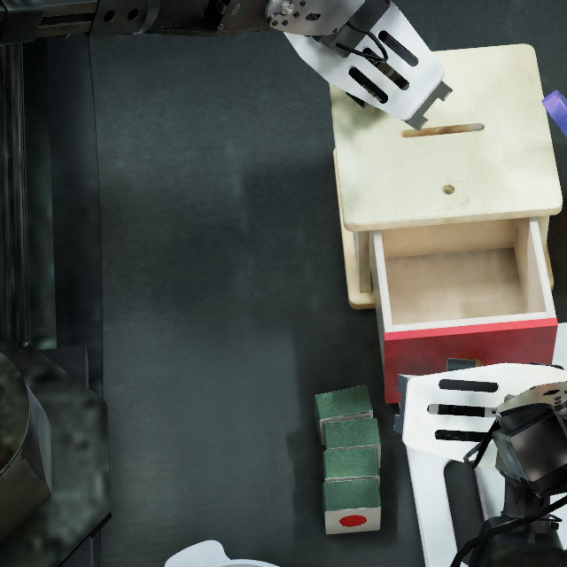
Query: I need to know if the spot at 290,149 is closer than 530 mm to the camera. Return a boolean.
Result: False
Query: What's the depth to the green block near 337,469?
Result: 1069 mm
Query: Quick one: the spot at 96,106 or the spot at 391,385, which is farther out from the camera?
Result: The spot at 96,106
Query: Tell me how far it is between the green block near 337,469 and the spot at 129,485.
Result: 150 mm
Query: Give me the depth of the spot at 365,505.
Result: 1053 mm
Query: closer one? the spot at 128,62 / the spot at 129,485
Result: The spot at 129,485
